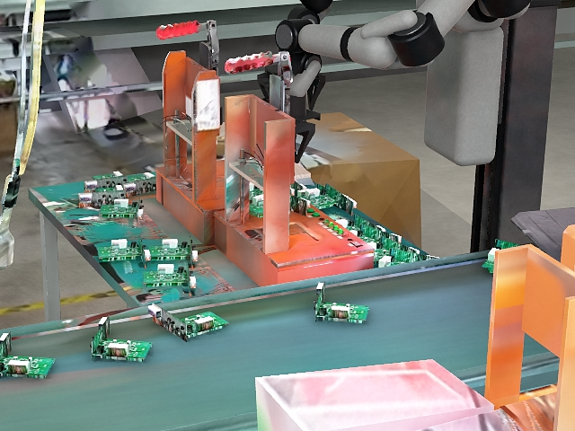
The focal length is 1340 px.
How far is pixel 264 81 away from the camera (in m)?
2.867

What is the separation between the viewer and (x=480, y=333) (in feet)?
7.257

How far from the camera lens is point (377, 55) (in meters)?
2.370

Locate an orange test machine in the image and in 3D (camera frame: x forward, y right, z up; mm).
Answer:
(194,91), at (2629, -183, 245)

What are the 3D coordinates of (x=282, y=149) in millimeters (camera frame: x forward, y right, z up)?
(2398, -9, 118)

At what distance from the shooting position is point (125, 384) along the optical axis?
6.623 ft

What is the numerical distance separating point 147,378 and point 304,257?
0.497 meters

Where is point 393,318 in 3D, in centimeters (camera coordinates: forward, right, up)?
(226.3, 17.9, -17.4)

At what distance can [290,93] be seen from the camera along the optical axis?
8.417ft

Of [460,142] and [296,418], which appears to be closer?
[296,418]

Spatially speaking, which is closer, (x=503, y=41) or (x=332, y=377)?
(x=332, y=377)

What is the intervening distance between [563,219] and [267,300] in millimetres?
595

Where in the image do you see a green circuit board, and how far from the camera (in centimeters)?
(296, 204), 265.2 centimeters

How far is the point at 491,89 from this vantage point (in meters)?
2.676

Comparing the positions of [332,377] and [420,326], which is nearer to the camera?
[332,377]

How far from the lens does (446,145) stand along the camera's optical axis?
2.739m

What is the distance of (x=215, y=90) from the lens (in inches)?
104.20

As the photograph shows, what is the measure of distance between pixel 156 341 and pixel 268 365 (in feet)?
0.652

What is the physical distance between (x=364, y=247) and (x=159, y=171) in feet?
1.984
